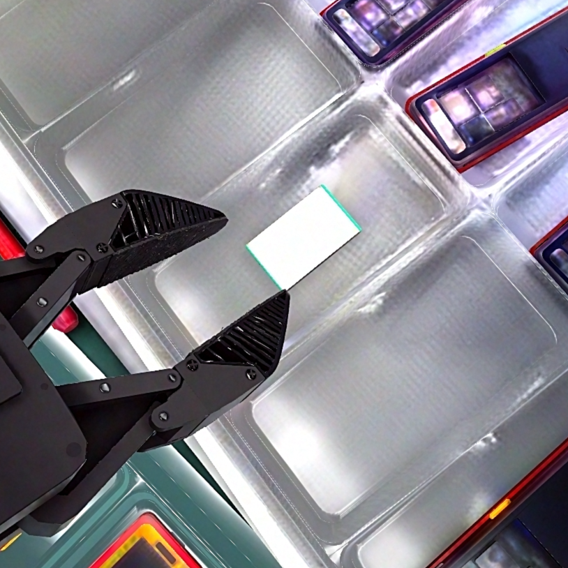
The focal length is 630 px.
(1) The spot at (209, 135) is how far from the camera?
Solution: 36.8 centimeters
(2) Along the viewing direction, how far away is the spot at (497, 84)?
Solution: 35.7 centimeters
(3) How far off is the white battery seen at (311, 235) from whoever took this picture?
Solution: 35.1 centimeters
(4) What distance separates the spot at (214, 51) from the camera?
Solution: 37.5 centimeters
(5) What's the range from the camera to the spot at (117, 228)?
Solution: 26.0 centimeters
